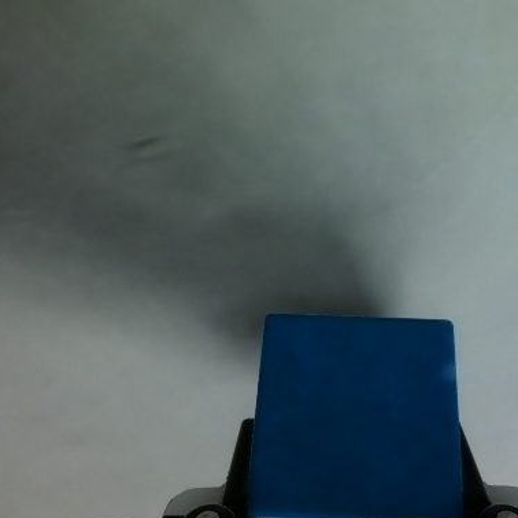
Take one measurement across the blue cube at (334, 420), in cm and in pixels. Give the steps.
True size ≈ 4.9 cm
Edge pixels: (254, 417), (458, 425)
Size in pixels = √((458 − 254)² + (425 − 417)²) = 204 px
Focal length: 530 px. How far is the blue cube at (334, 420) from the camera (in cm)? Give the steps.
Depth = focal length × true size / size in pixels = 530 × 4.9 / 204 = 12.7 cm
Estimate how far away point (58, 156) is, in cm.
13.8
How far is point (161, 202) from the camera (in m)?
0.150
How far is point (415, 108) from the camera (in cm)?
14.1
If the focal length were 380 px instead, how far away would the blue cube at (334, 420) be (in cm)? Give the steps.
Depth = focal length × true size / size in pixels = 380 × 4.9 / 204 = 9.1 cm
